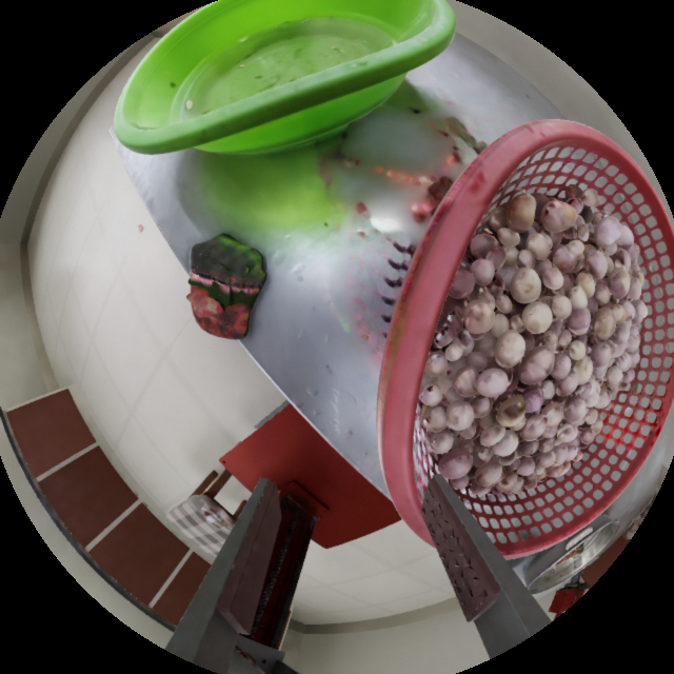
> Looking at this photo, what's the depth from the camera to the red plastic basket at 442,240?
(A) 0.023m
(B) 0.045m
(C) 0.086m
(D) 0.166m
(C) 0.086m
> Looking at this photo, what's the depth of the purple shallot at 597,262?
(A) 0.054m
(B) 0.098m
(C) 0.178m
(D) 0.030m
(B) 0.098m
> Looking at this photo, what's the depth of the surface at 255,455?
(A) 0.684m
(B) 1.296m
(A) 0.684m
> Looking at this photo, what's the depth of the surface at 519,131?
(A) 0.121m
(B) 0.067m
(B) 0.067m
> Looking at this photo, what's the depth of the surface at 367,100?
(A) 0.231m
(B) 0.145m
(B) 0.145m
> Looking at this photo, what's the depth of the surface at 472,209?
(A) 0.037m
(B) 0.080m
(B) 0.080m
